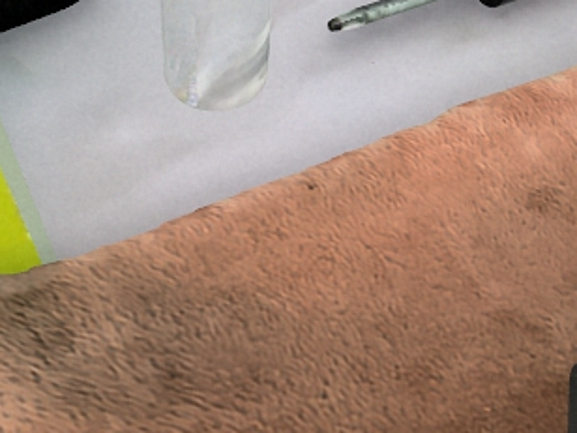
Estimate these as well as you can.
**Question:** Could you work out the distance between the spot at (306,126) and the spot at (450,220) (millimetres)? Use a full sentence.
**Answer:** The spot at (306,126) and the spot at (450,220) sit about 51 mm from each other.

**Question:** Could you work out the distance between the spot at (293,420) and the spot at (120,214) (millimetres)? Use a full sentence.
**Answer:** The spot at (293,420) and the spot at (120,214) sit about 76 mm from each other.

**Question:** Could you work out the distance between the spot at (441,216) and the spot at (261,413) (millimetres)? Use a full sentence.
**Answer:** The spot at (441,216) and the spot at (261,413) sit about 72 mm from each other.

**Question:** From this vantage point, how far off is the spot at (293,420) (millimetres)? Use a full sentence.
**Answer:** Looking through the camera, the spot at (293,420) is about 245 mm away.

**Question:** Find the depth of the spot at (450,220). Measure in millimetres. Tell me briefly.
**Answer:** The scene depth at the spot at (450,220) is 281 mm.

